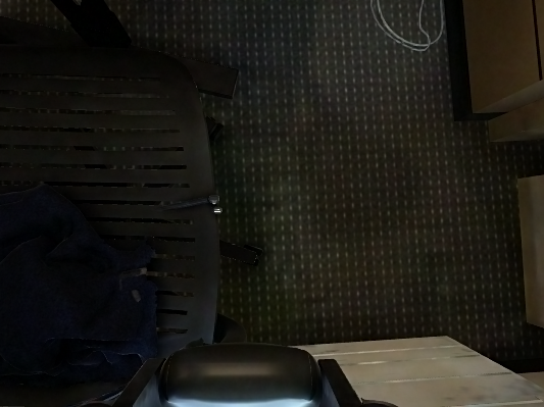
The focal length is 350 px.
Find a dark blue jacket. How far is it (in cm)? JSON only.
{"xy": [25, 317], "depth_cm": 39.3}
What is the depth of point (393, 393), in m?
0.56
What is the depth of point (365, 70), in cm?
95.2
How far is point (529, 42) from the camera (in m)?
0.70
